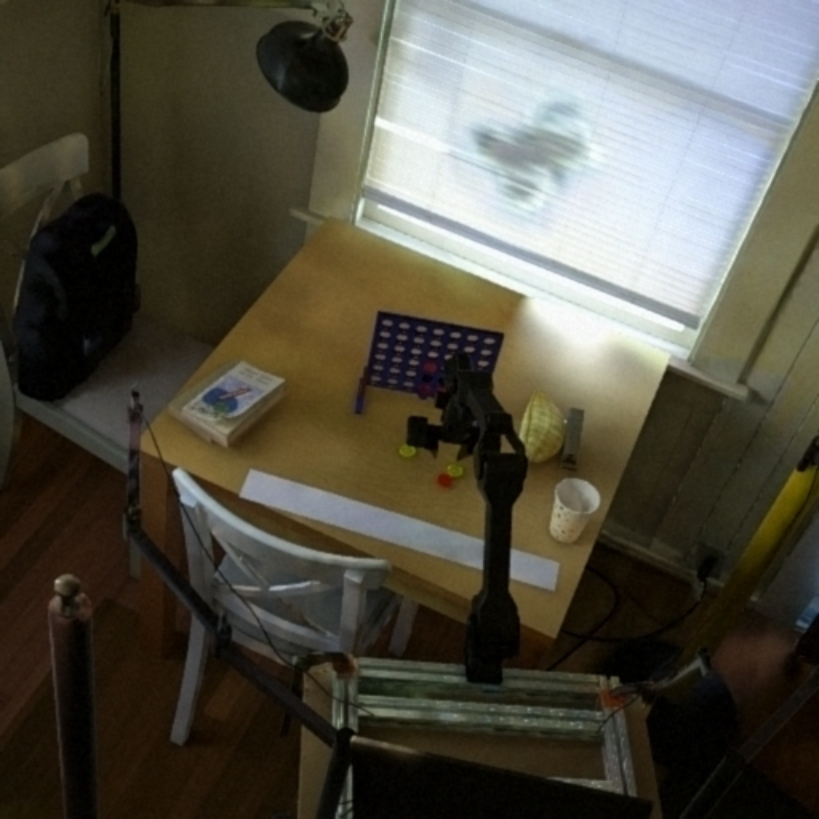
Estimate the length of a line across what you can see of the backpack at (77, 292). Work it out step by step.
Real size ≈ 42.7 cm
Opposite edges: (77, 200), (77, 386)
Size in the image = 386 - 200 = 186 px
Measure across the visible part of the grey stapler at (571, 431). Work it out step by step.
Real size ≈ 13.5 cm
Opposite edges: (567, 468), (575, 408)
Size in the image = √((575 - 567)² + (468 - 408)²) = 61 px
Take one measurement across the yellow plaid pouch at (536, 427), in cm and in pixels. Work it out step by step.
Real size ≈ 9.2 cm
Opposite edges: (521, 427), (564, 427)
Size in the image = 564 - 521 = 43 px
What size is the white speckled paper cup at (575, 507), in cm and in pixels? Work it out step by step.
Real size ≈ 12.4 cm
Opposite edges: (570, 541), (580, 480)
Size in the image = √((580 - 570)² + (541 - 480)²) = 62 px
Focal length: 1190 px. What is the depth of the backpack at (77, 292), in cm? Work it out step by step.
Depth = focal length × real size / size in the image = 1190 × 42.7 / 186 = 273.2 cm
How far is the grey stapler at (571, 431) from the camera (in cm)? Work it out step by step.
Depth = focal length × real size / size in the image = 1190 × 13.5 / 61 = 263.4 cm
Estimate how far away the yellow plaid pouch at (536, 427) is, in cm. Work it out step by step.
Depth = focal length × real size / size in the image = 1190 × 9.2 / 43 = 254.6 cm
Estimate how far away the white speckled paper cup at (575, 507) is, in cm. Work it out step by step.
Depth = focal length × real size / size in the image = 1190 × 12.4 / 62 = 238.0 cm
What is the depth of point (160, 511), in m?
2.48
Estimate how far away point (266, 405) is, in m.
2.42
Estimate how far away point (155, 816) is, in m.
2.62
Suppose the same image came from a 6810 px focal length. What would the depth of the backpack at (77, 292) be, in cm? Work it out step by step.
Depth = focal length × real size / size in the image = 6810 × 42.7 / 186 = 1563.4 cm
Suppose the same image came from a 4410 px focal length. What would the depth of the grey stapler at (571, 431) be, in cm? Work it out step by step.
Depth = focal length × real size / size in the image = 4410 × 13.5 / 61 = 976.0 cm
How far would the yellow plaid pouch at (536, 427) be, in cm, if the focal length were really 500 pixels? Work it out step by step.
Depth = focal length × real size / size in the image = 500 × 9.2 / 43 = 107.0 cm
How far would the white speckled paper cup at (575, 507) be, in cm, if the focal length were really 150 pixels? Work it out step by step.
Depth = focal length × real size / size in the image = 150 × 12.4 / 62 = 30.0 cm
